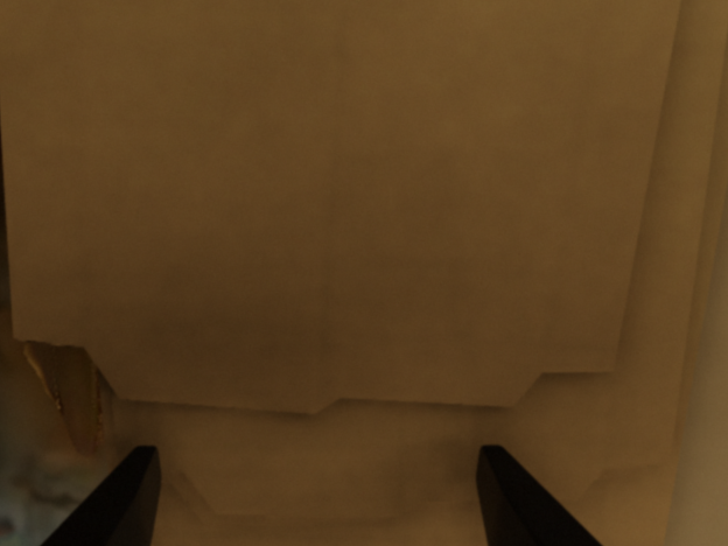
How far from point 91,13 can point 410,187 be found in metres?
0.065

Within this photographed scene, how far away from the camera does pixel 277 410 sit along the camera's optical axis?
0.423 feet

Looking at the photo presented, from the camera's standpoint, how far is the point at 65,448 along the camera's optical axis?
183mm

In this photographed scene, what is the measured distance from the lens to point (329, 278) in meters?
0.121

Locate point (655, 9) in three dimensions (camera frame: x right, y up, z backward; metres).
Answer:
(0.051, 0.046, -0.110)

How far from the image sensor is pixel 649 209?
0.127m

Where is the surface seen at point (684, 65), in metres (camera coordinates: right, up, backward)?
(0.059, 0.039, -0.119)

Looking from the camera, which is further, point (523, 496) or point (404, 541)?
point (404, 541)

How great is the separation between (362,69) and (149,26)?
38 mm

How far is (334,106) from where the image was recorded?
0.365ft

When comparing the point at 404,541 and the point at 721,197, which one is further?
the point at 404,541

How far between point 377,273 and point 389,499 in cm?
5.4

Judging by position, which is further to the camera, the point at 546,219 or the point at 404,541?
the point at 404,541

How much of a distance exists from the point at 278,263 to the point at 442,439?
5.4 centimetres

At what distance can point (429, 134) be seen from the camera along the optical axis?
11.4cm

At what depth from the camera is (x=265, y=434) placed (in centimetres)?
13.6

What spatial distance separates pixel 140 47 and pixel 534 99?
2.81 inches

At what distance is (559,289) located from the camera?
12.5 cm

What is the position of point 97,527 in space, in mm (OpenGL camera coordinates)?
(-44, -42, -102)

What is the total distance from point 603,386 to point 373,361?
0.050 meters

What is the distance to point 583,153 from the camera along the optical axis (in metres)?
0.117
